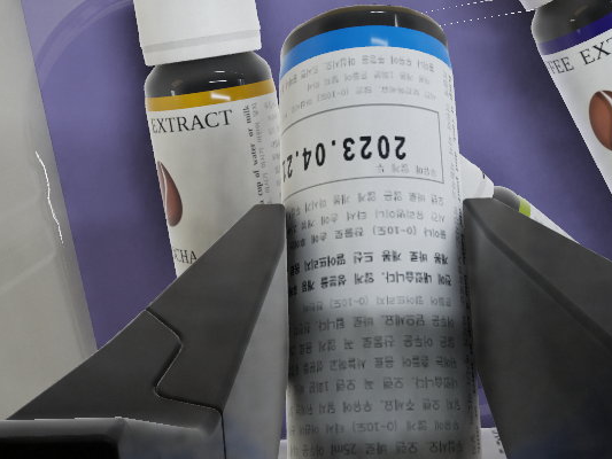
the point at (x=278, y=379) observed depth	9.3 centimetres
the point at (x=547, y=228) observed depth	9.6 centimetres
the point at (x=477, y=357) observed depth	10.3 centimetres
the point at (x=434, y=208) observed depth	10.1 centimetres
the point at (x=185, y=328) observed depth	7.3 centimetres
